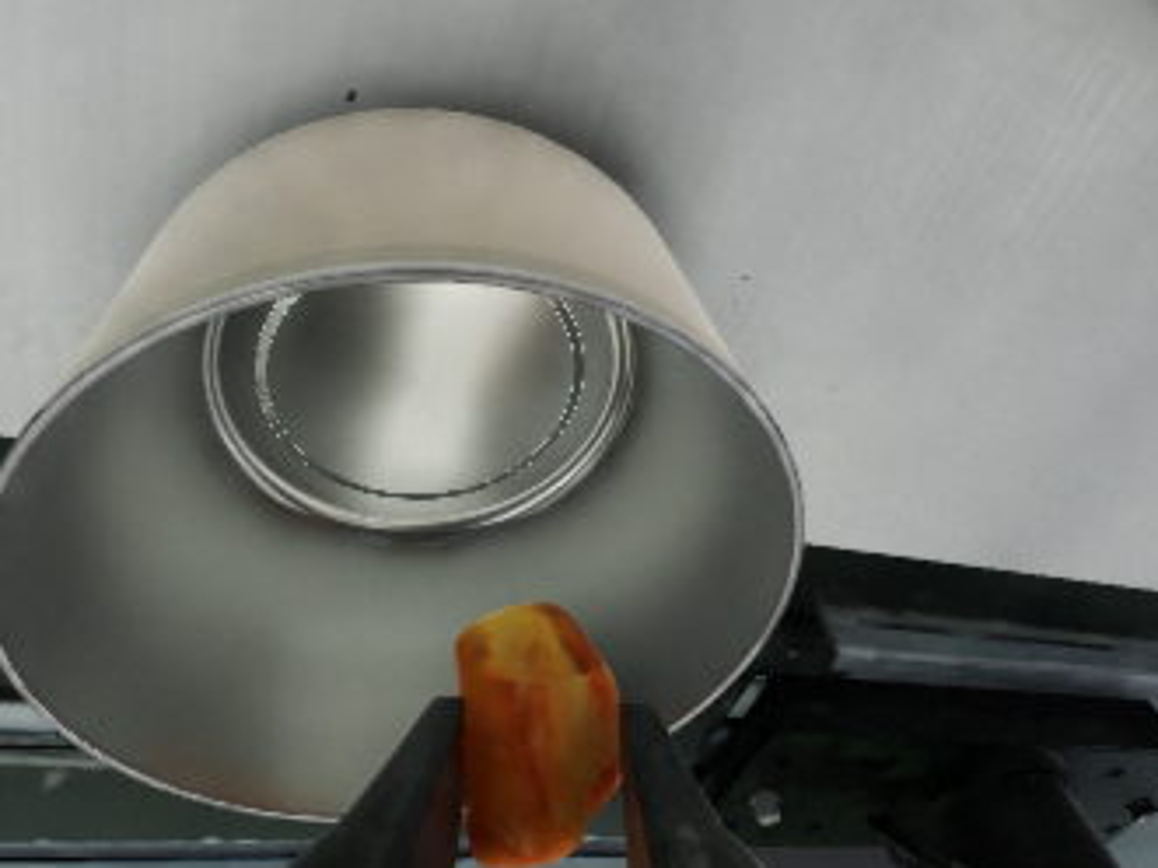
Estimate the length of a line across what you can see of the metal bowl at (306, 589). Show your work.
Physical size ≈ 12.4 cm
Edge pixels: (205, 804), (629, 199)
Apparent size = √((629 - 205)² + (804 - 199)²) = 739 px
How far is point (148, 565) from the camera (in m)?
0.135
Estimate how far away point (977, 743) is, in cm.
25.4
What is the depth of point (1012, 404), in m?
0.203
